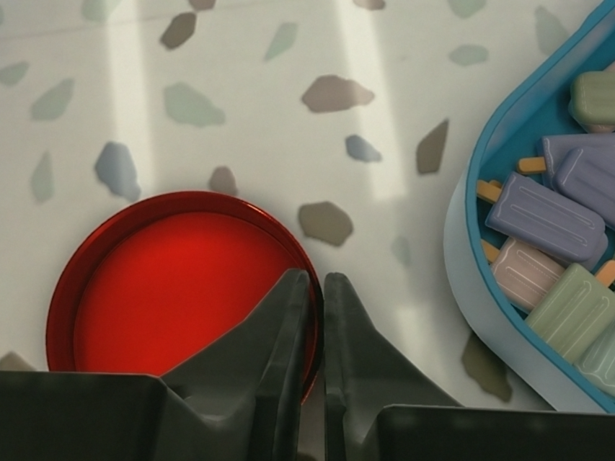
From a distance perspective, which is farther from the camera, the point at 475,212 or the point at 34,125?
the point at 34,125

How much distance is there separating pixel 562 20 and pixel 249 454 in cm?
17.2

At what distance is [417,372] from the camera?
0.091m

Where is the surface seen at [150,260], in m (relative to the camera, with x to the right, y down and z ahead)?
(-0.041, 0.008, 0.166)

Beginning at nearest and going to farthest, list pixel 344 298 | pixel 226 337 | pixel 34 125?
pixel 226 337 < pixel 344 298 < pixel 34 125

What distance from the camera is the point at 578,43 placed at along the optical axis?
14.3cm

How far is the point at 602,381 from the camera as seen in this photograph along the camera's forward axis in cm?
15.5

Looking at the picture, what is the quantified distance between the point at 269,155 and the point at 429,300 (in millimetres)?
60

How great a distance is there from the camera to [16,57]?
19.4cm

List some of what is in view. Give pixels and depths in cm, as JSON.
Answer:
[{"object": "ice lolly", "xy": [557, 222], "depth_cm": 16.3}]

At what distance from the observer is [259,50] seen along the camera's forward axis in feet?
0.634

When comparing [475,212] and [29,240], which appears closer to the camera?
[475,212]

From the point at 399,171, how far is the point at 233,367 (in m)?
0.106

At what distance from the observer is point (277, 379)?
8.3 cm

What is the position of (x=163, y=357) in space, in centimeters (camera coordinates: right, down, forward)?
(-3.6, 3.2, 16.0)

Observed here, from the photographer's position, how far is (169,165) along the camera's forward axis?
184mm

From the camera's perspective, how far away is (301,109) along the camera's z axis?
18.8cm

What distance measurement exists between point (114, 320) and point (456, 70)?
0.120 metres
